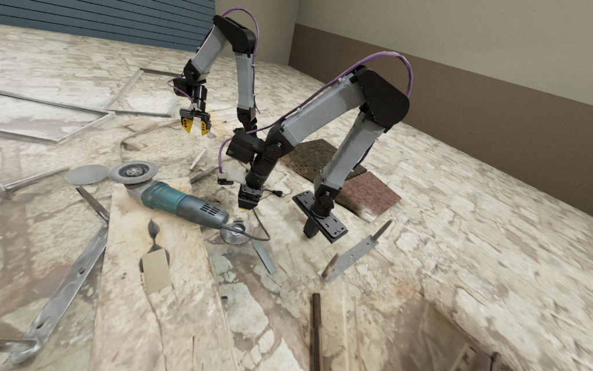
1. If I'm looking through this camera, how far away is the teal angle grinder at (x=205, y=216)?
0.430 m.
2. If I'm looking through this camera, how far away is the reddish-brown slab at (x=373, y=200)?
0.916 m.
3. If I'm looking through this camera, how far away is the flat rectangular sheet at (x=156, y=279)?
0.352 m.
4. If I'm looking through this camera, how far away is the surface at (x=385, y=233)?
0.788 m.
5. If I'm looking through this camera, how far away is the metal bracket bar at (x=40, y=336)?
0.360 m.
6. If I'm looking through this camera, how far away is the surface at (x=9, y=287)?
0.405 m.
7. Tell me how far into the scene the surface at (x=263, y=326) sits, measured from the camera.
0.455 m.
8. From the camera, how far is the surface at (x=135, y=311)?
0.312 m.
